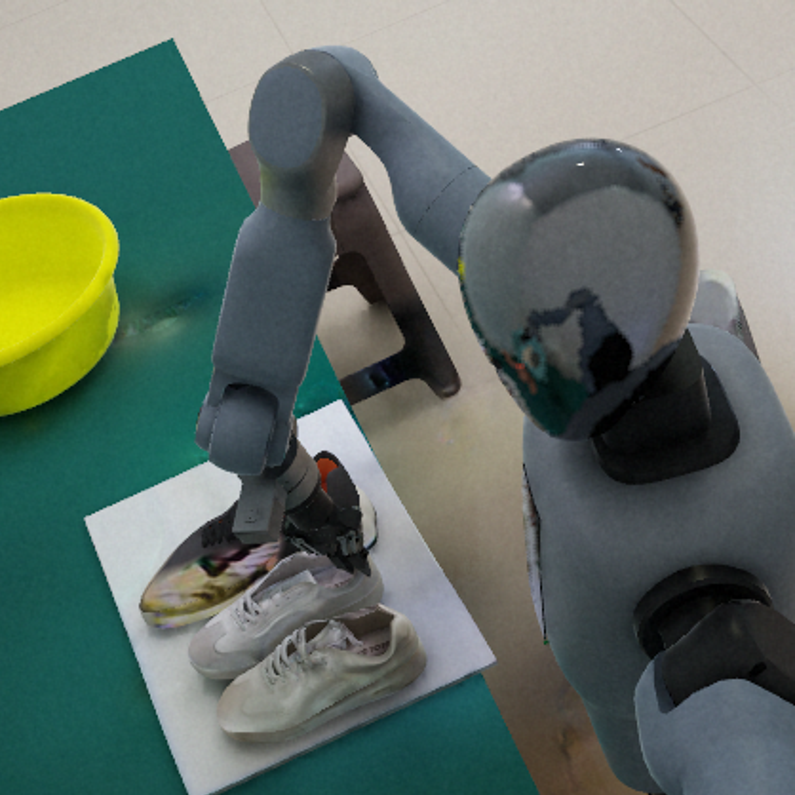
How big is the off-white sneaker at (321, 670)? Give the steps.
True size: about 24.3 cm
Edge pixels: (217, 718), (414, 628)
Size in pixels = sqrt((414 - 217)^2 + (718 - 628)^2) = 217 px
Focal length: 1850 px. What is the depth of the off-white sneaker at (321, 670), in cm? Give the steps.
Distance = focal length * true size / size in pixels = 1850 * 24.3 / 217 = 207.2 cm
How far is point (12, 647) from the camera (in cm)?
232.0
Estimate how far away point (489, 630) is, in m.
3.060
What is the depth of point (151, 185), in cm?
297.2
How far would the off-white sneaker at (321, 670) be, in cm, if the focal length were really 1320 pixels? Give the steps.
Distance = focal length * true size / size in pixels = 1320 * 24.3 / 217 = 147.8 cm
